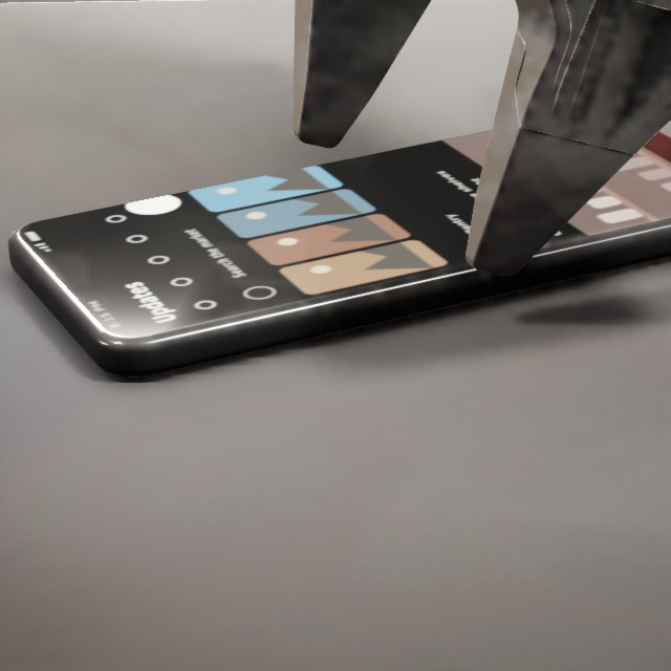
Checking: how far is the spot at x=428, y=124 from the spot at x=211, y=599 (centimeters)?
23.5 centimetres
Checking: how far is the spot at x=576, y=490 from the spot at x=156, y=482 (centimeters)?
7.7 centimetres
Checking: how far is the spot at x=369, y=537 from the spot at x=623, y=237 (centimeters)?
12.5 centimetres
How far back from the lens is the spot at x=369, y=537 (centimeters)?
40.8 centimetres
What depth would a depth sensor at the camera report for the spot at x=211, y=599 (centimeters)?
39.1 centimetres
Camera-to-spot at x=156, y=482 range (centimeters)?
42.9 centimetres
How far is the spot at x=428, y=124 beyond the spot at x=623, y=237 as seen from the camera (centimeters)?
9.6 centimetres
